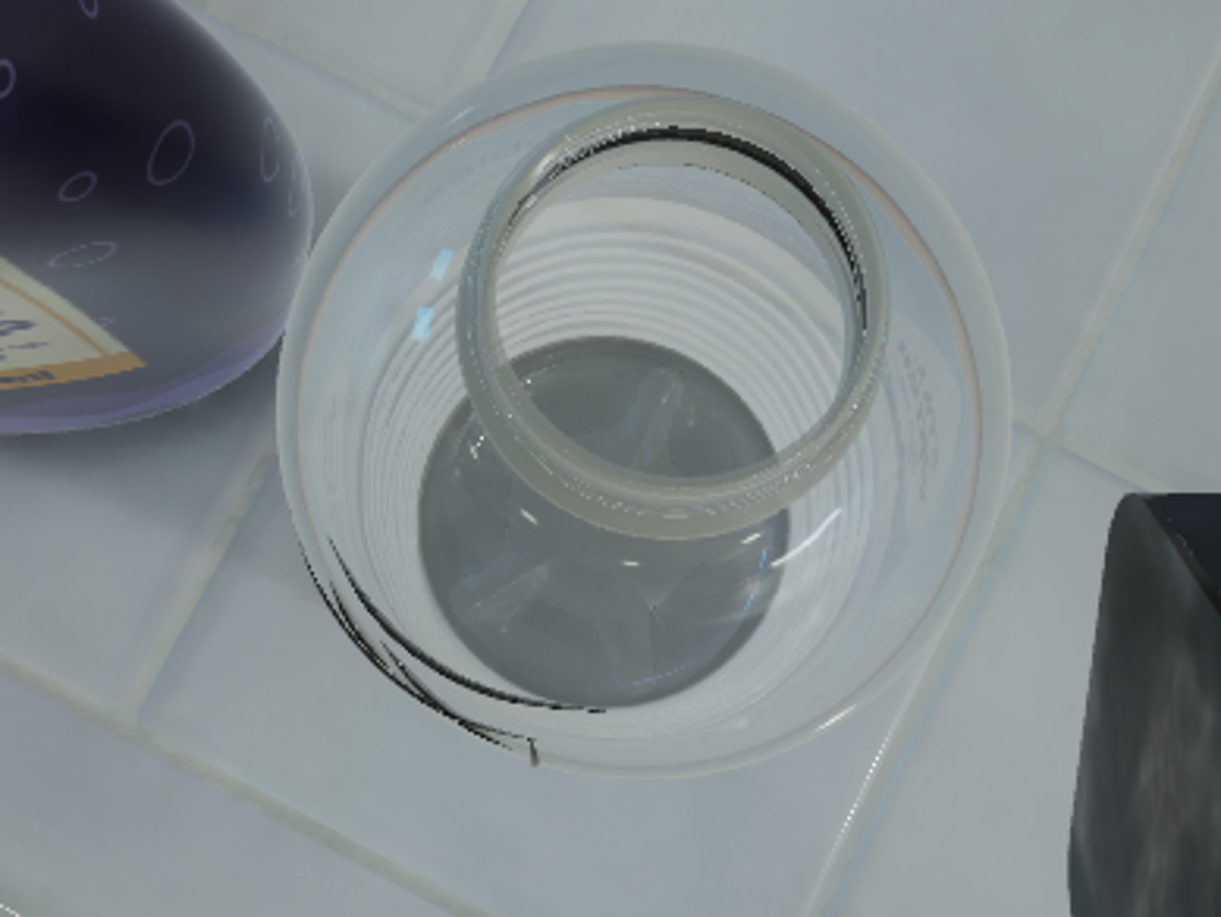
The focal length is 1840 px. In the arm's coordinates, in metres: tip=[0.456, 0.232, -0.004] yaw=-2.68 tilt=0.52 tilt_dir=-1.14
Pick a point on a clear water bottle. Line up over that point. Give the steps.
Clear water bottle: pixel (582, 309)
Going straight down, the gripper lands at: (515, 665)
Error right in the picture ≈ 0.006 m
Error up in the picture ≈ 0.051 m
Picture right, in the arm's axes = (cos(yaw), sin(yaw)) = (cos(-2.68), sin(-2.68)) = (-0.895, -0.445)
Picture up, in the arm's axes = (-sin(yaw), cos(yaw)) = (0.445, -0.895)
Move = error right · picture right + error up · picture up = 0.006 · (-0.895, -0.445) + 0.051 · (0.445, -0.895) = (0.017, -0.048) m
Target = tip + move = (0.456, 0.232) + (0.017, -0.048) = (0.473, 0.184) m
Distance to move = √(0.017² + (-0.048)²) = 0.051 m
Lined up to begin with (within 0.02 m)? 0.051 ≥ 0.02, so no
